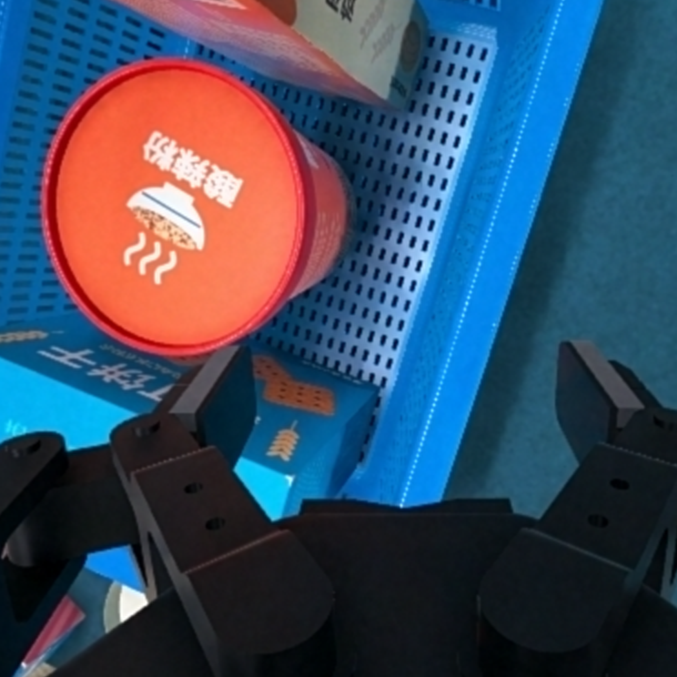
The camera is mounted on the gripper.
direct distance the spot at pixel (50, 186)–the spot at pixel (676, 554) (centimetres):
26
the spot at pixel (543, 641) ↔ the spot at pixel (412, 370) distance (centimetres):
29
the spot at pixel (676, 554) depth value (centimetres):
10
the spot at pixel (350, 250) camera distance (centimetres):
35
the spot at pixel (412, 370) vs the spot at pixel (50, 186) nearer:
spot at pixel (50, 186)
